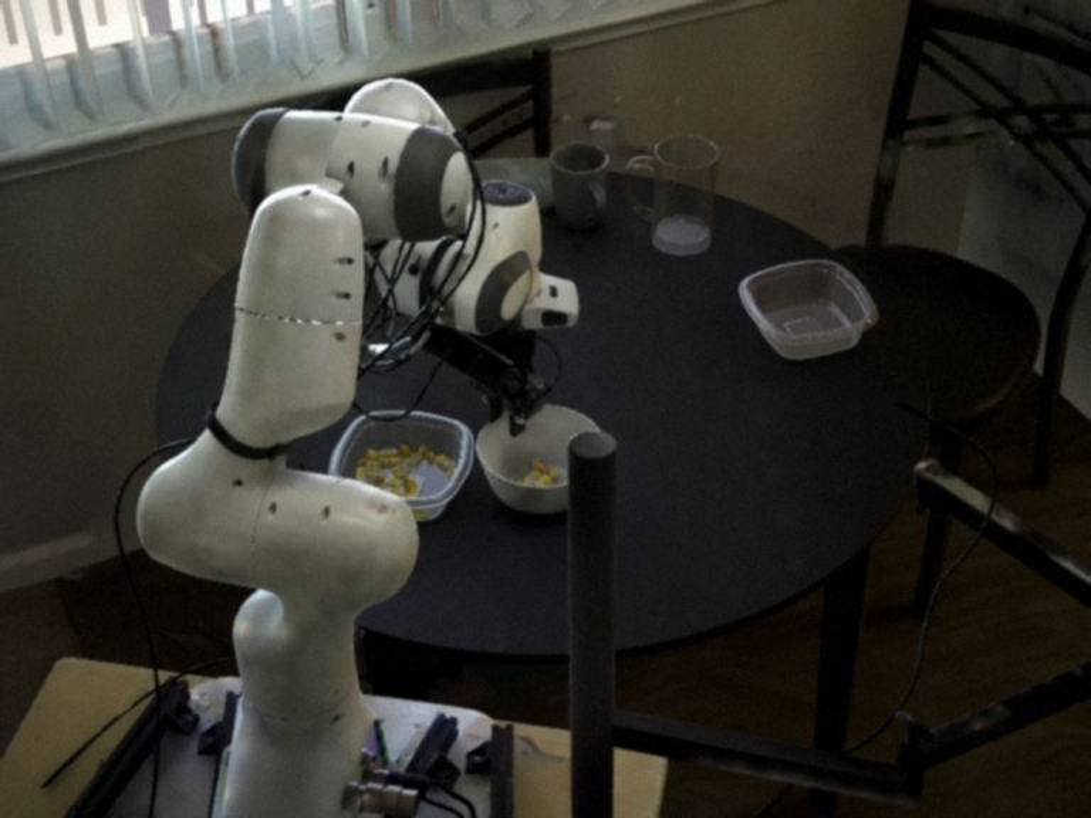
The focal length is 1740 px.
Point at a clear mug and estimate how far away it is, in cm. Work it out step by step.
Location: (691, 159)
Endpoints: (662, 251), (673, 136)
Size in the image = sqrt((673 - 662)^2 + (251 - 136)^2) = 116 px
True size ≈ 17.3 cm
Distance from the camera = focal length * true size / size in the image = 1740 * 17.3 / 116 = 259.5 cm
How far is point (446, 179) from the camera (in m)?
1.521
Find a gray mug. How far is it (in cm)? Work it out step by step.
Location: (587, 169)
Endpoints: (578, 142), (578, 228)
Size in the image = 228 - 142 = 86 px
True size ≈ 13.3 cm
Distance from the camera = focal length * true size / size in the image = 1740 * 13.3 / 86 = 269.1 cm
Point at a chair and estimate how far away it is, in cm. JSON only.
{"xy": [975, 337], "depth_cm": 293.4}
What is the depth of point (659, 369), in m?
2.418
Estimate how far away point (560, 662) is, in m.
2.020
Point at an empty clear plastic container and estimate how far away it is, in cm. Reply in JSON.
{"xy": [828, 296], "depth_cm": 252.9}
